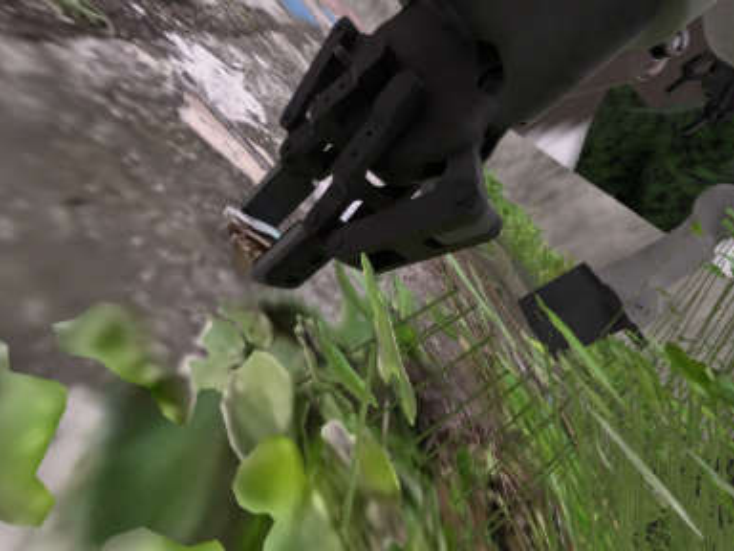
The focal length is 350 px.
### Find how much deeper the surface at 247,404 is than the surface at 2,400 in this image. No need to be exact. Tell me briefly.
Roughly 3 centimetres.

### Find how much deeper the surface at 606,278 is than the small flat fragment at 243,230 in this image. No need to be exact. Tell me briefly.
Roughly 68 centimetres.

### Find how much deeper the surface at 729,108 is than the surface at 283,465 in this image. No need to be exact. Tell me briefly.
Roughly 60 centimetres.

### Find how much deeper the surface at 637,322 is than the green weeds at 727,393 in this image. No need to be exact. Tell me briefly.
Roughly 72 centimetres.

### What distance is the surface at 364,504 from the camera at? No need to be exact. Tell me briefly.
Close to 8 centimetres.

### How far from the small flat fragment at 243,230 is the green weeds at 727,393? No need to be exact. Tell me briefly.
My estimate is 23 centimetres.

